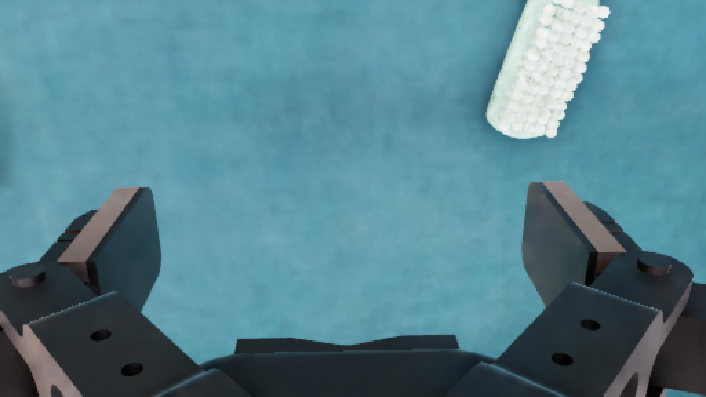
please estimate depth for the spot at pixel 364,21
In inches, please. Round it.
It's about 12in away.
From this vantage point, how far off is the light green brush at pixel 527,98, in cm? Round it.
Approximately 30cm.
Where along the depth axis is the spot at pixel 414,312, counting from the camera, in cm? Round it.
Roughly 38cm from the viewpoint.
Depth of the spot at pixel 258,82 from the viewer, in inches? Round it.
About 13in from the camera.
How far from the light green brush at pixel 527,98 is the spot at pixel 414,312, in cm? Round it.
15cm
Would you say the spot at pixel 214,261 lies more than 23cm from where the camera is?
yes
